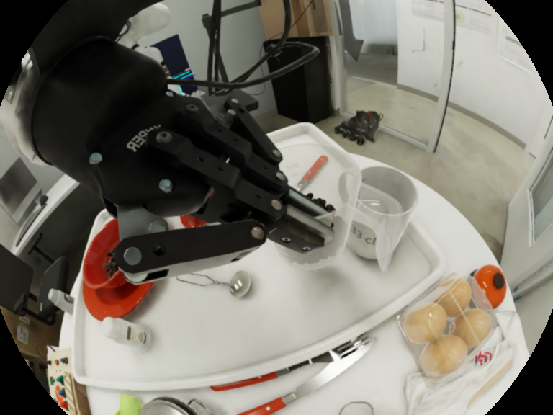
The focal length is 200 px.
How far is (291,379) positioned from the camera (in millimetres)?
172

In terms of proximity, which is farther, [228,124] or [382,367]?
[382,367]

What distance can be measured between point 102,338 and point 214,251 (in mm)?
393

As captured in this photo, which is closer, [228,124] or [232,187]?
[232,187]

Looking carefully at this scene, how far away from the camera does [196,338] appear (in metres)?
0.215

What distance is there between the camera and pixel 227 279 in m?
0.269

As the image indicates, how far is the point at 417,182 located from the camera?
1.058 feet

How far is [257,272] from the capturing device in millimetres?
269

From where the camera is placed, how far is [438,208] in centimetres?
27.6

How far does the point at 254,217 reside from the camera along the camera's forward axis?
0.092 metres

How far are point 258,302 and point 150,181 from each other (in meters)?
0.219

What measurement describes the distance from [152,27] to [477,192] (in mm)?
2116

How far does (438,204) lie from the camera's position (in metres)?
0.280

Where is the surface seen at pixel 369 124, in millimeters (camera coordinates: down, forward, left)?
(-724, 1537, -812)

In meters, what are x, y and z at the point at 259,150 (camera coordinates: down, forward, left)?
(-0.033, 0.116, 0.010)

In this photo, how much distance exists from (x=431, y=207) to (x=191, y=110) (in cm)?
37.0
